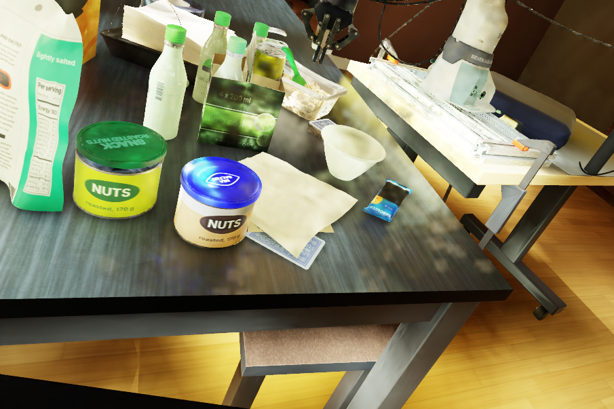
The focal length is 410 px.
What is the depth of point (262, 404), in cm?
107.1
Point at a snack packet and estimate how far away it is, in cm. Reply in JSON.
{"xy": [396, 193], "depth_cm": 69.9}
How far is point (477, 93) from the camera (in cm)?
102.1
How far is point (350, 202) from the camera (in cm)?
63.1
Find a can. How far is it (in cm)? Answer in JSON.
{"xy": [90, 195], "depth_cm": 42.7}
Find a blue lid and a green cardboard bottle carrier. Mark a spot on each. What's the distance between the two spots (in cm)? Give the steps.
Blue lid: pixel (205, 186), depth ≈ 44.0 cm
Green cardboard bottle carrier: pixel (252, 102), depth ≈ 62.3 cm
Offset across the image ≈ 12.0 cm
Depth offset = 62.3 - 44.0 = 18.3 cm
Straight-line distance = sqrt(offset across the image^2 + depth offset^2) = sqrt(12.0^2 + 18.3^2) = 21.9 cm
